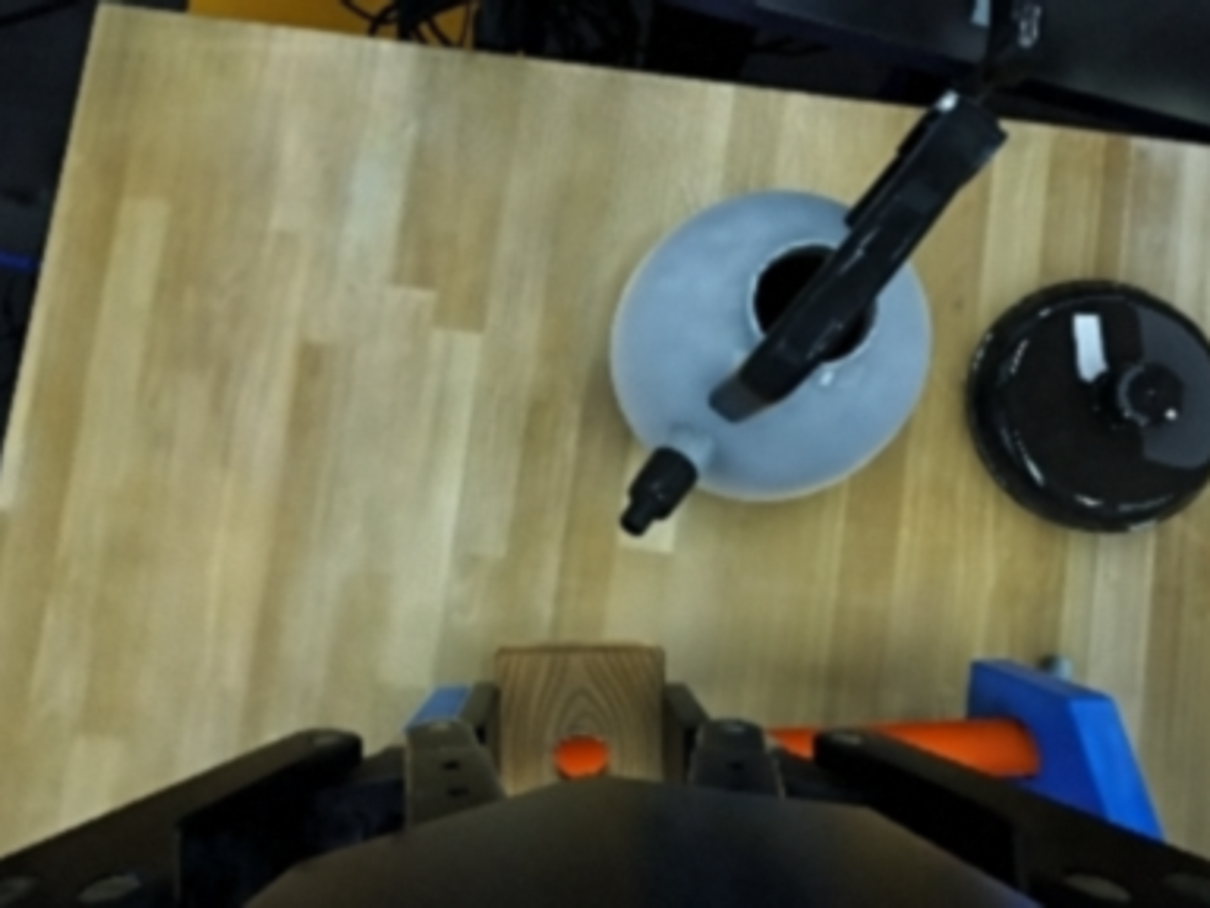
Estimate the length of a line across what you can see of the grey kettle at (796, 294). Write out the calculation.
Physical span ≈ 11.8 cm
Opposite edges: (747, 192), (875, 456)
Apparent span = sqrt((875 - 747)^2 + (456 - 192)^2) = 293 px
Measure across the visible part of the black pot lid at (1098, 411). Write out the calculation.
Physical span ≈ 12.0 cm
Opposite edges: (1098, 281), (1098, 532)
Apparent span = 532 - 281 = 251 px
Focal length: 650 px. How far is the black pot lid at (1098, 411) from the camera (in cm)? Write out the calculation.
Distance from the camera = focal length * physical span / apparent span = 650 * 12.0 / 251 = 31.1 cm
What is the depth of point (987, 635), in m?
0.31
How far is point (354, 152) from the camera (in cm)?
33.9
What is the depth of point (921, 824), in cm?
9.9
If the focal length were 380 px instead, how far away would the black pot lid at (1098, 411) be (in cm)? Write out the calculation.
Distance from the camera = focal length * physical span / apparent span = 380 * 12.0 / 251 = 18.2 cm
